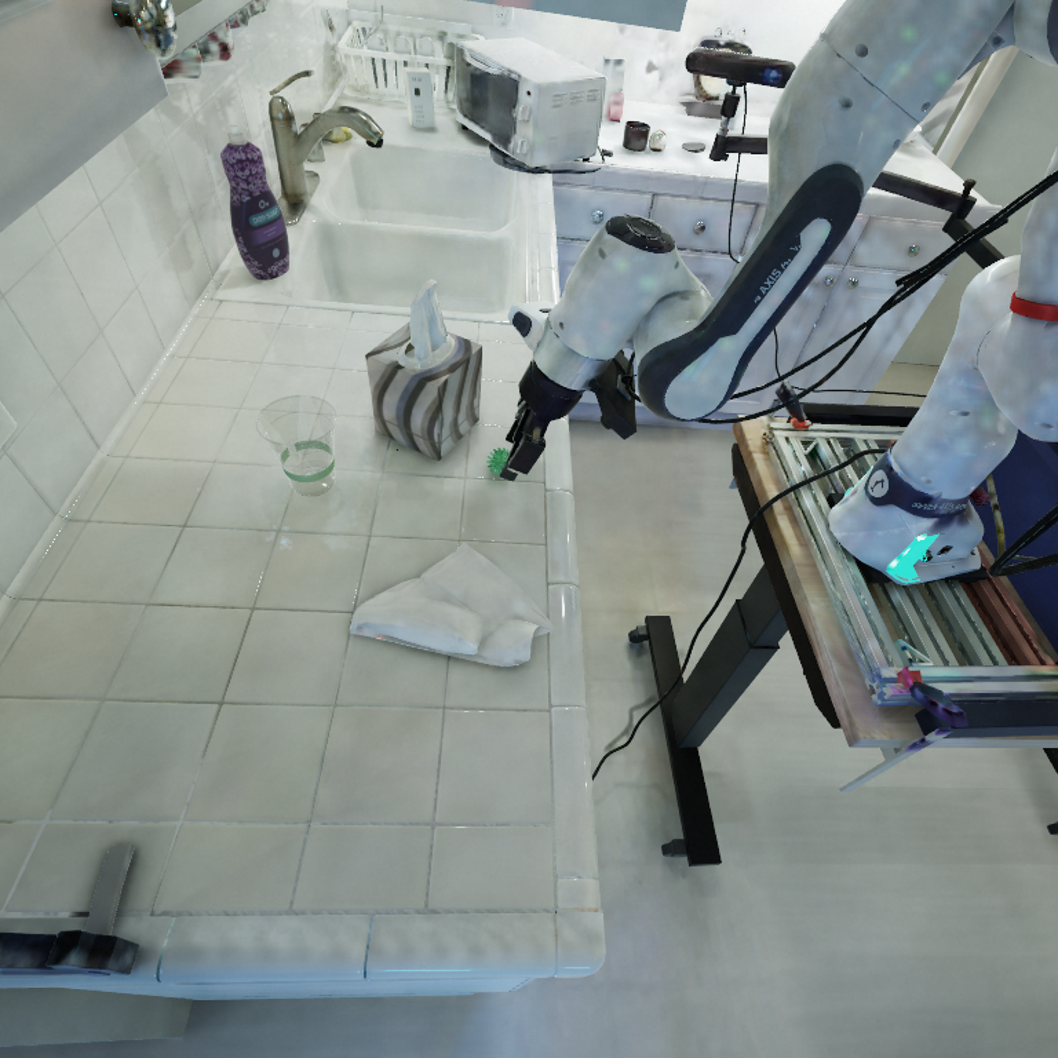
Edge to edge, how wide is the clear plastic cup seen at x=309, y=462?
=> Just about 0.084 m.
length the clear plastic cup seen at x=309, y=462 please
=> 0.121 m end to end.
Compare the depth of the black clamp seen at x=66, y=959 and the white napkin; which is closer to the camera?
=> The black clamp, by the look of it.
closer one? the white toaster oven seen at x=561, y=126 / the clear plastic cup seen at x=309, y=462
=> Pretty sure it's the clear plastic cup.
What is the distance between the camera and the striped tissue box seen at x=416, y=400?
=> Roughly 0.787 m.
